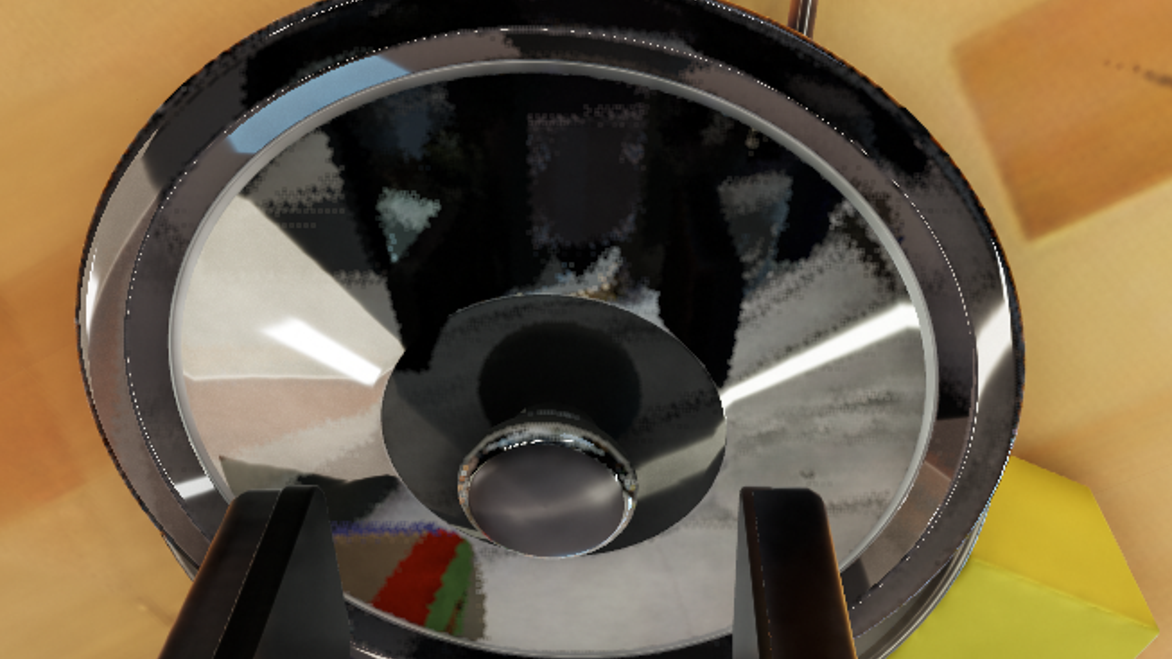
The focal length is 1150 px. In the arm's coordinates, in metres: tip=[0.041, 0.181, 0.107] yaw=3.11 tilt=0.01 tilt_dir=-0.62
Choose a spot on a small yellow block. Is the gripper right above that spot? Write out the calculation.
Small yellow block: at (1004, 629)
Spot straight below the gripper: (548, 490)
Error right in the image ~ 0.054 m
Error up in the image ~ -0.036 m
Image right, in the arm's axes = (cos(yaw), sin(yaw)) = (cos(3.11), sin(3.11)) = (-1.000, 0.032)
Image up, in the arm's axes = (-sin(yaw), cos(yaw)) = (-0.032, -1.000)
Move = error right * image right + error up * image up = 0.054 * (-1.000, 0.032) + (-0.036) * (-0.032, -1.000) = (-0.053, 0.038) m
Goal = tip + move = (0.041, 0.181) + (-0.053, 0.038) = (-0.012, 0.219) m
Length of the move = sqrt((-0.053)**2 + 0.038**2) = 0.065 m
Lined up (within 0.02 m)? 0.065 >= 0.02, so no
